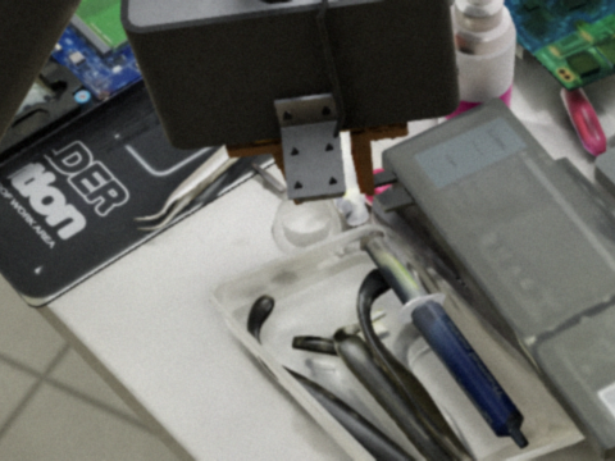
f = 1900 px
i need the depth for the tweezers seen at (197,177)
Use a full sentence.
=> Along the camera's viewing axis, the tweezers seen at (197,177) is 1037mm out.
Quick check: how far is the thermal paste syringe seen at (441,342) from the grey laptop battery seen at (463,178)? Use a full sentence.
=> In the real scene, the thermal paste syringe seen at (441,342) and the grey laptop battery seen at (463,178) are separated by 86mm, point to point.
What is the distance between the camera and the point at (187,275)? Use a full sentence.
=> Relative to the camera, the point at (187,275) sits at a depth of 1012mm.
Quick one: depth of the thermal paste syringe seen at (441,342)? Use a full sentence.
=> Measured from the camera, the thermal paste syringe seen at (441,342) is 952mm away.
What is the distance between the tweezers seen at (197,177) and the point at (92,386), measured point to point? Use a full sentence.
=> The estimated distance from the point at (92,386) to the tweezers seen at (197,177) is 970mm.
distance from camera to the point at (242,95)? Use a full sentence.
=> The range from the camera to the point at (242,95) is 864mm.
